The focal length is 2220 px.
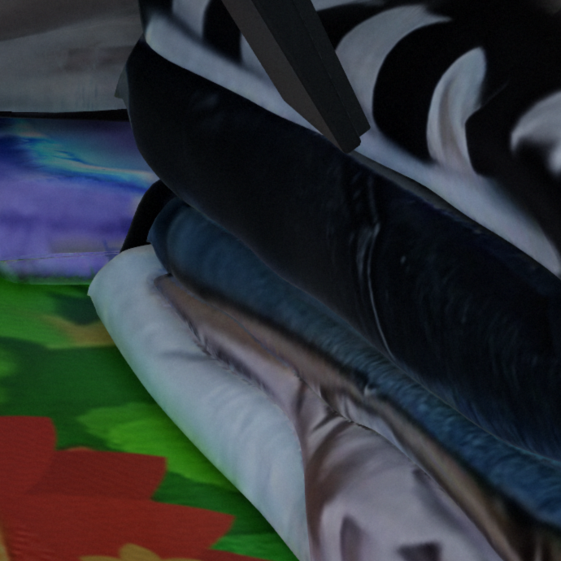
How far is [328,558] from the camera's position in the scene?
49.8 cm

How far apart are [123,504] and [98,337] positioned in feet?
0.384

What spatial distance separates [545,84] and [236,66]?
162mm

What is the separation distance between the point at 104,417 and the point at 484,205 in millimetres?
184

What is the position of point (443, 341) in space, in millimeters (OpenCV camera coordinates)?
(34, 13, 464)

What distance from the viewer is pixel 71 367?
638 mm

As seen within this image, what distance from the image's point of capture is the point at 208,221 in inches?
24.76

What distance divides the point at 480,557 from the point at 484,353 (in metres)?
0.045

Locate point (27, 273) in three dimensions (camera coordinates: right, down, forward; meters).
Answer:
(-0.080, -0.002, 0.698)

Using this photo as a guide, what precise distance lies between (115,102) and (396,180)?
0.788ft

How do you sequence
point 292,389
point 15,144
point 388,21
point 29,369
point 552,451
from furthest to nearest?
point 15,144 → point 29,369 → point 292,389 → point 388,21 → point 552,451

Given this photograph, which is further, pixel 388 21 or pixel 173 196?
pixel 173 196

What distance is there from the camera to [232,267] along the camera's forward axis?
0.596 m

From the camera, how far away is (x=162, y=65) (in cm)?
63.9

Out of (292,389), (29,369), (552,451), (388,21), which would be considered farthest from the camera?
(29,369)

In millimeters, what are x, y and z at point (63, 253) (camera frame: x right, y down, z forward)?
(-68, -9, 701)

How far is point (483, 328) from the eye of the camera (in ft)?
1.477

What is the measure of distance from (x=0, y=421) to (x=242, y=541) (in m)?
0.084

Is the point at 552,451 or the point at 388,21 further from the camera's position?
the point at 388,21

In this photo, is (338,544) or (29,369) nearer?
(338,544)

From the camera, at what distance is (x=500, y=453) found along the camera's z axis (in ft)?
1.525

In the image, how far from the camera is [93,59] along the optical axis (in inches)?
28.08

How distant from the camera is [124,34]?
0.718 meters
